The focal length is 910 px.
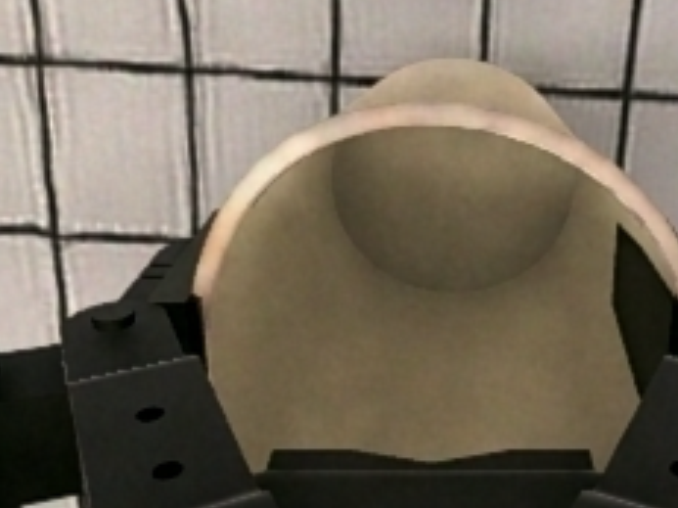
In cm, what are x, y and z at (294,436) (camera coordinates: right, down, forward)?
(-0.6, 2.8, 14.9)

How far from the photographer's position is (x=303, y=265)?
17.3cm

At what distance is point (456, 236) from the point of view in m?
0.20

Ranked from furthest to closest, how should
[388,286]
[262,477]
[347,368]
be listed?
[388,286] > [347,368] > [262,477]

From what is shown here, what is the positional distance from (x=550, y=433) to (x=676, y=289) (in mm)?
46

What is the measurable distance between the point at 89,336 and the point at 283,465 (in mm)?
34

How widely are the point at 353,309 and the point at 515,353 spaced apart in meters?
0.03

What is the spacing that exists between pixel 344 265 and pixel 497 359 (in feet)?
0.13

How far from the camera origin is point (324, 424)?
15.7cm

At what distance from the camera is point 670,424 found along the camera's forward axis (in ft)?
0.26

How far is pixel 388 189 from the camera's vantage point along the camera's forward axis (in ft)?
0.65

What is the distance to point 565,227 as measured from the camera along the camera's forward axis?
193 mm

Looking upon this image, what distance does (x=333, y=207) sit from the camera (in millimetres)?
199

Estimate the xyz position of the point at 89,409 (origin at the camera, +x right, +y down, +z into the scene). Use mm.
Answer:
(-22, 14, 88)

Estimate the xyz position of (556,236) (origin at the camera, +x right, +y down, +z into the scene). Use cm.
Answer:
(4.8, -0.4, 19.5)

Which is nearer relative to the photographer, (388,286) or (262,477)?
(262,477)

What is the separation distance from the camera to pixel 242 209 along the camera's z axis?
0.12m

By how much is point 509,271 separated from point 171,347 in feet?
0.35

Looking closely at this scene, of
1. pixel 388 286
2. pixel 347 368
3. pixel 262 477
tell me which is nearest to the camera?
pixel 262 477

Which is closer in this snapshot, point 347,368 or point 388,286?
point 347,368

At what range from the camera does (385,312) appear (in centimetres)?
19.3

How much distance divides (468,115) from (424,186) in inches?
3.43
